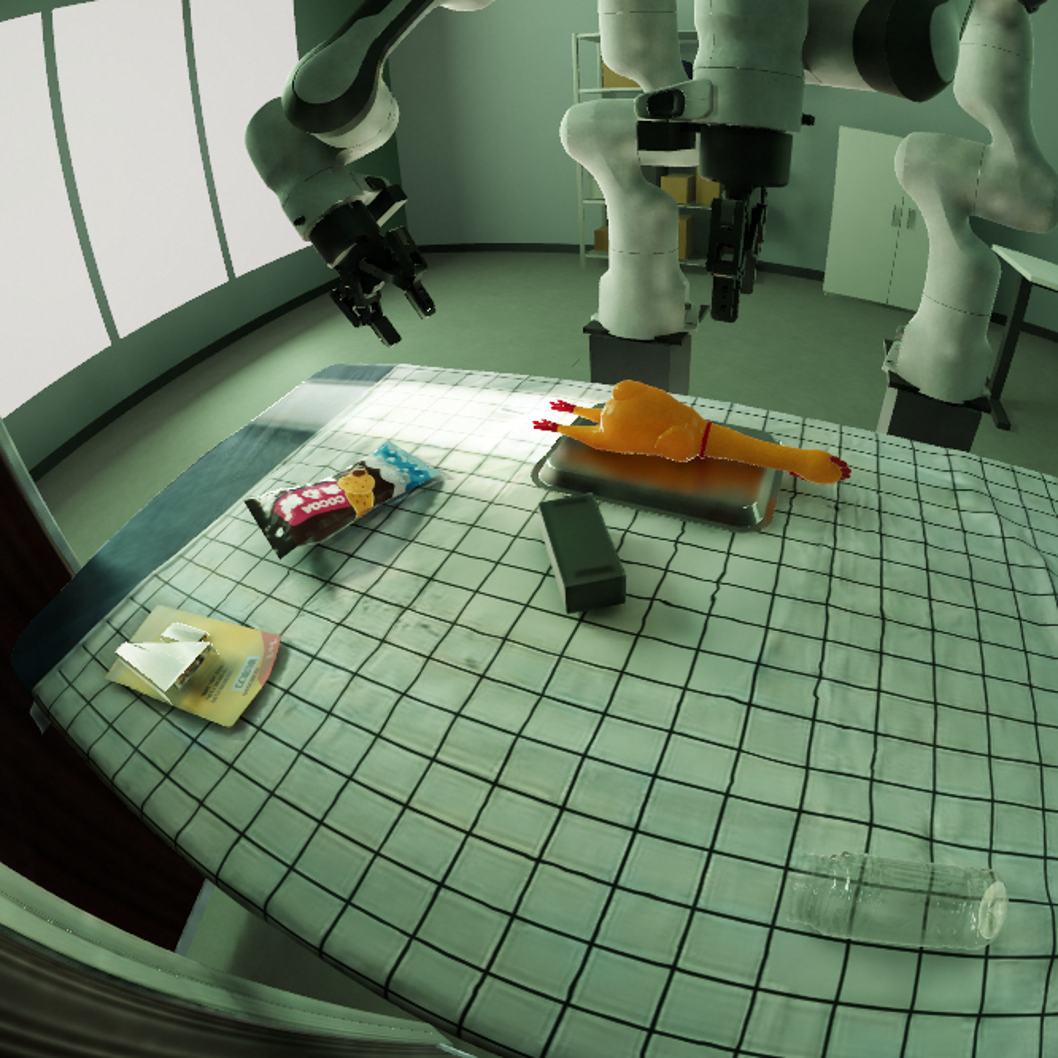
the dark grey box near (574,536) grasp width: 2 in
the clear plastic jar near (874,899) to the dark grey box near (574,536) straight line: 14 in
the clear plastic jar distance to camera: 9 in
